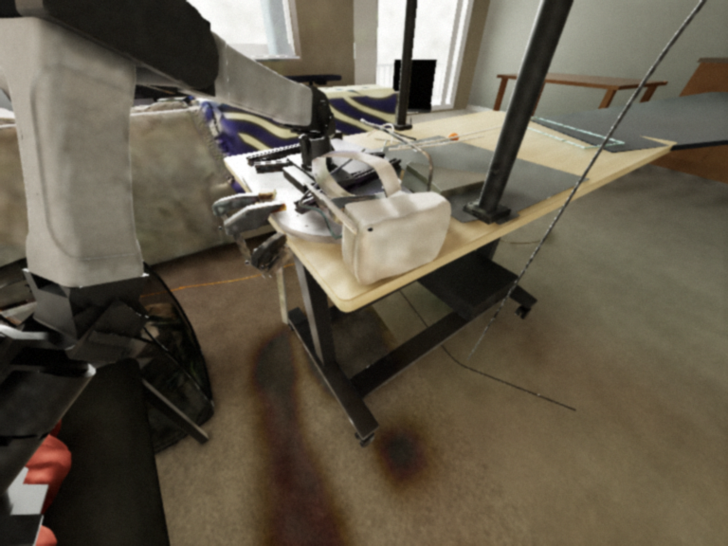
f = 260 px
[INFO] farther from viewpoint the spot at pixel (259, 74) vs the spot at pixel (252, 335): spot at pixel (252, 335)
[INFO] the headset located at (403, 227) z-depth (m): 0.306
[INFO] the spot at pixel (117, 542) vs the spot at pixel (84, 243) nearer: spot at pixel (84, 243)
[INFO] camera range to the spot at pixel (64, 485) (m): 0.396
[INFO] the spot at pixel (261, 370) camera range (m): 1.049
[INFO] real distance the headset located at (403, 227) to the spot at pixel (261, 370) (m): 0.976
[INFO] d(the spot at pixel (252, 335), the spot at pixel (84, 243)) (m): 1.047
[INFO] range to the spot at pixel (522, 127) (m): 0.375
